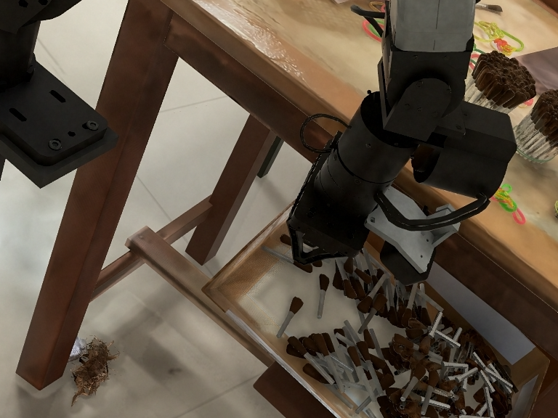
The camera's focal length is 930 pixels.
Out of pixel (391, 113) and the rubber bands at (509, 48), which one is the farther away? -> The rubber bands at (509, 48).
Measured from the camera, is pixel (482, 350) farther than pixel (336, 370)? -> Yep.
How far back from the lens is pixel (432, 255)? -> 82.9 cm.
Does the camera see pixel (20, 142) from a shorter distance than pixel (531, 83)? -> Yep.
